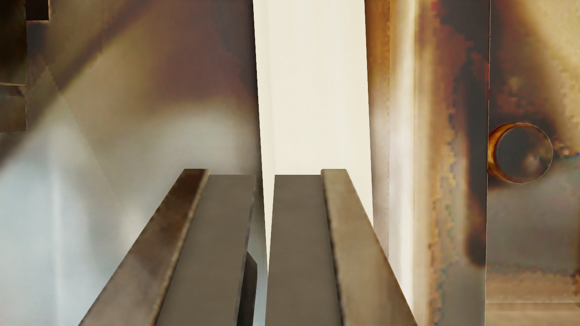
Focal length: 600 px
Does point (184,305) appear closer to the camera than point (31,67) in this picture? yes
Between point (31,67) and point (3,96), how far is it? ~12 mm
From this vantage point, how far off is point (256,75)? ~140 mm
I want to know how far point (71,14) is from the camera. ~139 mm
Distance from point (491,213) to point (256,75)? ~62 mm
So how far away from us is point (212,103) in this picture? ~140 mm
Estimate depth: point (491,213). ~133 mm
